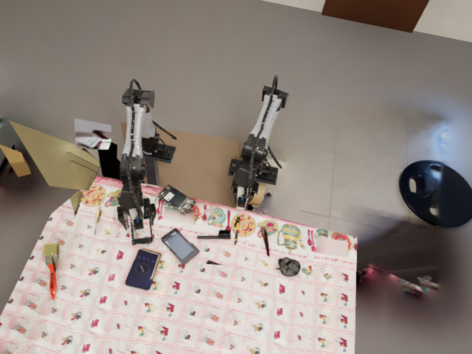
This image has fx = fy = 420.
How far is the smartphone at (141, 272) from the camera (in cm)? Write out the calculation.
Physical span ≈ 15.0 cm
Edge pixels: (136, 288), (150, 250)
Apparent span = √((150 - 136)² + (288 - 250)²) = 40 px
Distance = focal length × physical span / apparent span = 420 × 15.0 / 40 = 157.5 cm
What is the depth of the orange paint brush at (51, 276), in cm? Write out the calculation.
Physical span ≈ 20.5 cm
Edge pixels: (51, 242), (51, 297)
Apparent span = 297 - 242 = 55 px
Distance = focal length × physical span / apparent span = 420 × 20.5 / 55 = 156.5 cm
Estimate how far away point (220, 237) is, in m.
1.625
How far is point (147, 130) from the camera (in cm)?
162.4
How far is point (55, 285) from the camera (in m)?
1.466
